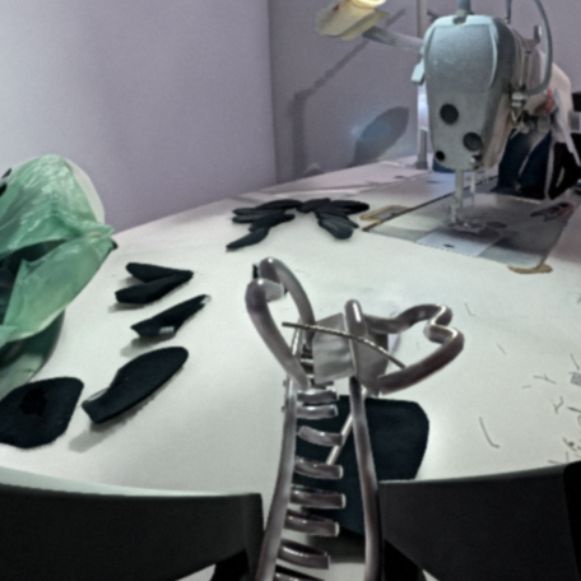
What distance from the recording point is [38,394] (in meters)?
0.19

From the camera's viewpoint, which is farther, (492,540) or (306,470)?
(306,470)

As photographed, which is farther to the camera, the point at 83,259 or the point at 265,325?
the point at 83,259

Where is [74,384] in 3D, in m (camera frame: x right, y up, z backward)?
(-0.122, -0.050, -0.198)

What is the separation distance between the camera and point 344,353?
82 mm

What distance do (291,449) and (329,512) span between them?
0.169 feet

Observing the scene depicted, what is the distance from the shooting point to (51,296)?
19.8cm

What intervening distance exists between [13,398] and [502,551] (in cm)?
24.1

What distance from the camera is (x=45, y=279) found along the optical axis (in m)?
0.20

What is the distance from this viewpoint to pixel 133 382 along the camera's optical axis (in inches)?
7.15

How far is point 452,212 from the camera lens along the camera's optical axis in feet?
1.24

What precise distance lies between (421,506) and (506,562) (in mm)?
20

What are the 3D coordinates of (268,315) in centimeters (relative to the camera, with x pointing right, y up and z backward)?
(-0.4, -0.4, -6.9)

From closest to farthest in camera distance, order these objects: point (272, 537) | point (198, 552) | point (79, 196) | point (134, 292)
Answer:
point (198, 552) → point (272, 537) → point (79, 196) → point (134, 292)

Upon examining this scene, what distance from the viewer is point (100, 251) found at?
23.1 cm

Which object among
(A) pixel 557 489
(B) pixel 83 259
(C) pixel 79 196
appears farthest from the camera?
(C) pixel 79 196

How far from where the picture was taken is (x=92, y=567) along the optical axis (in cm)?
2.2

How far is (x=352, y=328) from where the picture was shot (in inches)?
3.07

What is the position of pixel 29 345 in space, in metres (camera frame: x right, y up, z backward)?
(-0.155, -0.031, -0.202)

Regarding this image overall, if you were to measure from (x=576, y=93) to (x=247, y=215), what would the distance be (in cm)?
42.5

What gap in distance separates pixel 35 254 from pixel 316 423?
0.740 ft

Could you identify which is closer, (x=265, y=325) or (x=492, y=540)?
(x=492, y=540)
